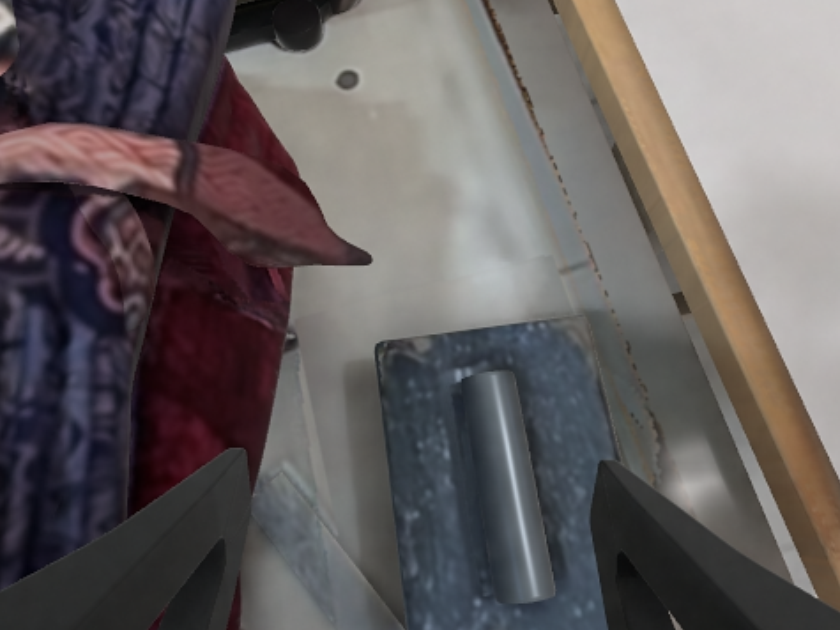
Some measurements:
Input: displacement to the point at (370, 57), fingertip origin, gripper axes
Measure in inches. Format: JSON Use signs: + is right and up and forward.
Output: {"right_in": -1.3, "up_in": 1.6, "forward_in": 12.7}
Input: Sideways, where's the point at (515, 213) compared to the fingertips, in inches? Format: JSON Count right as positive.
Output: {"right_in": 2.0}
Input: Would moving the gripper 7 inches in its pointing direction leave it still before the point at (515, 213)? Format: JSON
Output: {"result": true}
